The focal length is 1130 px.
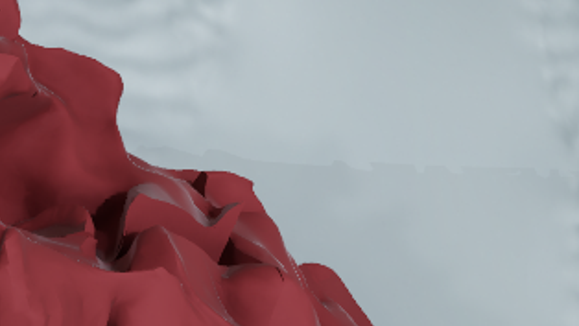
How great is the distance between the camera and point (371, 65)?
0.525 m

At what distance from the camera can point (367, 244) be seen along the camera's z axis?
47.9 cm

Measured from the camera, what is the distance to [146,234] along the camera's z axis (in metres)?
0.285

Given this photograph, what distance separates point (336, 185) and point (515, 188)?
89 mm

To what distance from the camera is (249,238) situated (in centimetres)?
32.7

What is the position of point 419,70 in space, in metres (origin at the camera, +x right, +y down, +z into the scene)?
(0.060, -0.043, 0.534)

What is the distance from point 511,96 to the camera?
0.548 meters

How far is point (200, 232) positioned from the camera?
304 millimetres

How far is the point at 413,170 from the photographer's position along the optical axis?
0.508 m

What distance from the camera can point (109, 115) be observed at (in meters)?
0.334

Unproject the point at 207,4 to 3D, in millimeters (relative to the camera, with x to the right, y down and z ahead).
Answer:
(-36, -70, 497)

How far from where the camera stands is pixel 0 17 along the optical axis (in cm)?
28.3

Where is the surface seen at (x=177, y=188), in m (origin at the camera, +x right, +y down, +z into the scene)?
(-0.030, 0.007, 0.306)

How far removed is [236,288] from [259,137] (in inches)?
7.77

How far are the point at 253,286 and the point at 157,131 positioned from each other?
0.607 feet

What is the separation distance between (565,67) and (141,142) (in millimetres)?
236

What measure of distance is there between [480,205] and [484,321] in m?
0.055
